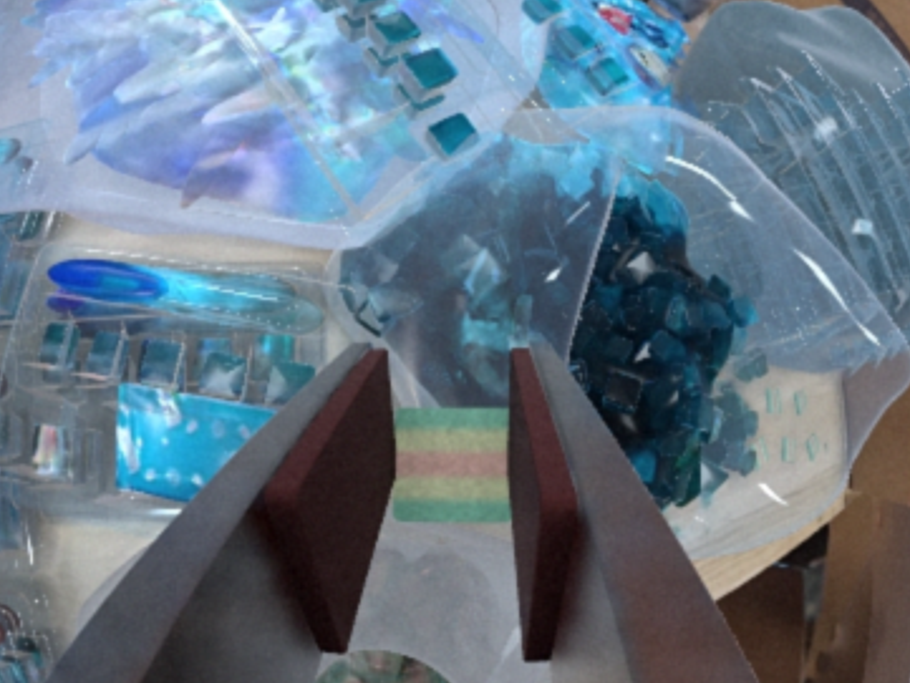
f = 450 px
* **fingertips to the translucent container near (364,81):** 16 centimetres
